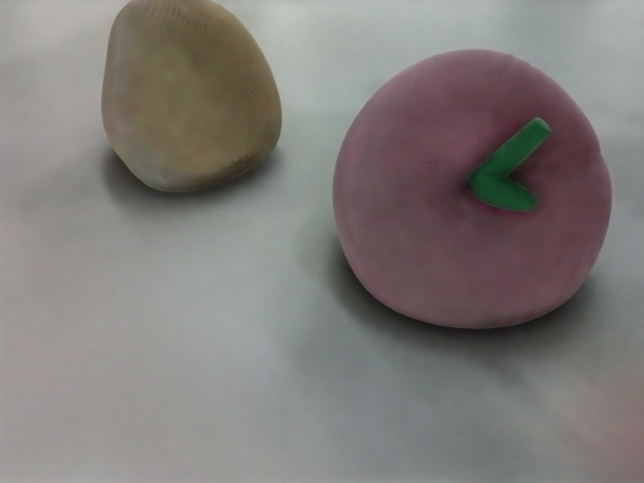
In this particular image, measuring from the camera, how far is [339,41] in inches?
11.20

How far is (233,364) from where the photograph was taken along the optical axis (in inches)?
5.14

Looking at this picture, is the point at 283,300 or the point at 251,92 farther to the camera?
the point at 251,92

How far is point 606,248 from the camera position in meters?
0.165

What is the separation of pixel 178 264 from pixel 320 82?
12.1cm

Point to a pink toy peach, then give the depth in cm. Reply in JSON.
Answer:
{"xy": [519, 210], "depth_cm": 12.8}

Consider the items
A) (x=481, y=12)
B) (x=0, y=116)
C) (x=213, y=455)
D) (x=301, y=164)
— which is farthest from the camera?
(x=481, y=12)

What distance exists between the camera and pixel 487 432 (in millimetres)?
118

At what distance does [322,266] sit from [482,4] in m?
0.240

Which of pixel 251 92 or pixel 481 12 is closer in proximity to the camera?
pixel 251 92

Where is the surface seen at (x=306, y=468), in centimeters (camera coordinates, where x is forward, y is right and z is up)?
(11.2, -0.3, -4.2)

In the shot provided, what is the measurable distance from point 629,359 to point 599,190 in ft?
0.124

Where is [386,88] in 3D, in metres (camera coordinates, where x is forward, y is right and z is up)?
(0.142, 0.015, 0.036)

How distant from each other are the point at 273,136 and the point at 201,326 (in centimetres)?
7.3

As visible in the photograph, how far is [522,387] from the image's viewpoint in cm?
12.7

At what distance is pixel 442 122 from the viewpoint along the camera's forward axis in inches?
5.16

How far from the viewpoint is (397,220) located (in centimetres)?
13.4

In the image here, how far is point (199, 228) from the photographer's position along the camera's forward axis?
0.168 m
